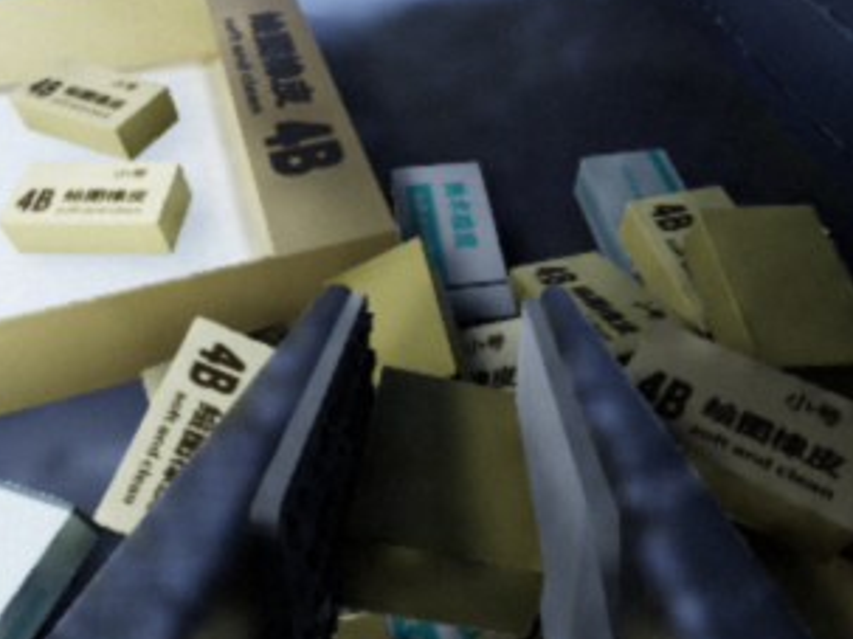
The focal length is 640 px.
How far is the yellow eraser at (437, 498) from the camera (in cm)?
7.0
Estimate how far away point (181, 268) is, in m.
0.150
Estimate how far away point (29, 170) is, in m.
0.153
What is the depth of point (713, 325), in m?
0.114
